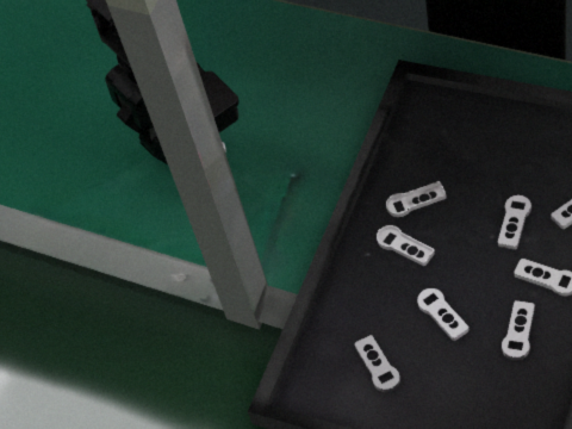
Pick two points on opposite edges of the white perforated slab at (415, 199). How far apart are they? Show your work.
Physical size ~ 5.8 cm
Opposite edges: (387, 209), (444, 190)
Apparent size = sqrt((444 - 387)**2 + (209 - 190)**2) = 60 px
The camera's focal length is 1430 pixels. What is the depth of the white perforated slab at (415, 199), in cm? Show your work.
Depth = focal length * physical size / apparent size = 1430 * 5.8 / 60 = 138.2 cm
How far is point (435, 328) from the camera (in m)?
1.308
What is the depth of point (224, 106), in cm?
128.6
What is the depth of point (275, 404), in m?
1.293
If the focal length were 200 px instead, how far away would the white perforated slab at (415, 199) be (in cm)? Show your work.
Depth = focal length * physical size / apparent size = 200 * 5.8 / 60 = 19.3 cm
